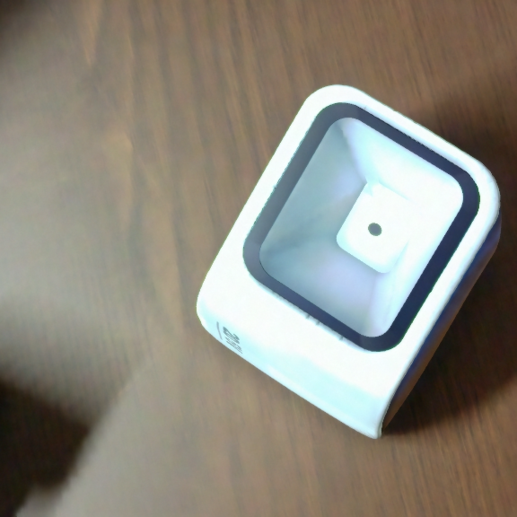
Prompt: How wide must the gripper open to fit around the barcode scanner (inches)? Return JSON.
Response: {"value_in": 3.7}

